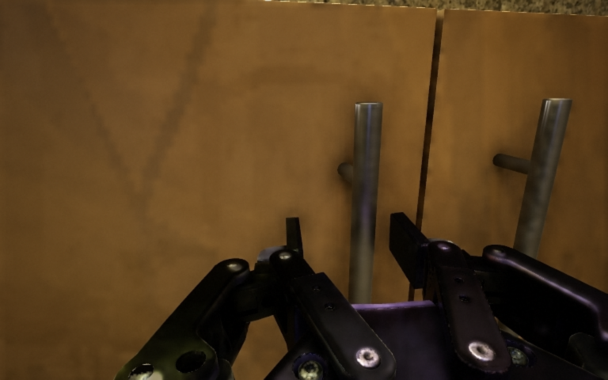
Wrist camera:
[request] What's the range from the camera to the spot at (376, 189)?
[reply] 147 millimetres
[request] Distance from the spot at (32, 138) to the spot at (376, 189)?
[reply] 155 millimetres
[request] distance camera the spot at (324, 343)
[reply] 76 millimetres
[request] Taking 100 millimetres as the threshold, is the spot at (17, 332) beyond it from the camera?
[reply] Yes
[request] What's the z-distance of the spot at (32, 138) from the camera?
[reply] 142 millimetres
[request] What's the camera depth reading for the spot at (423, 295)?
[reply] 128 millimetres
